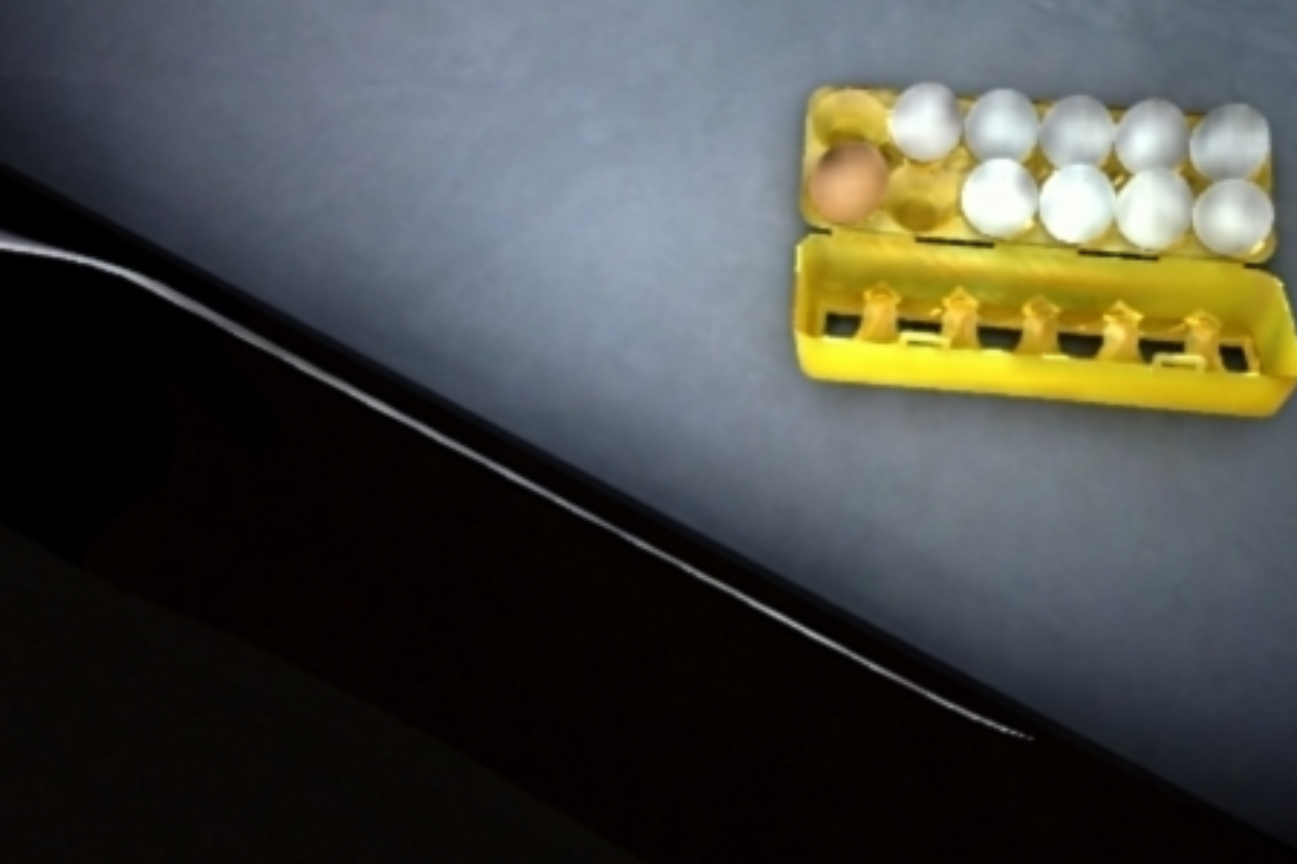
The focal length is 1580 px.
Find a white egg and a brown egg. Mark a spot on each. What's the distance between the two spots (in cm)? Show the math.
White egg: pixel (1162, 215), depth: about 86.5 cm
Brown egg: pixel (859, 169), depth: about 86.5 cm
Difference in the image plane: about 16.8 cm
Depth difference = 86.5 - 86.5 = 0.0 cm
Straight-line distance = sqrt(difference in the image plane^2 + depth difference^2) = sqrt(16.8^2 + 0.0^2) = 16.8 cm
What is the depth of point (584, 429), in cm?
87.1
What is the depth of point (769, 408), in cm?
87.6
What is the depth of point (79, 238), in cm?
117.4
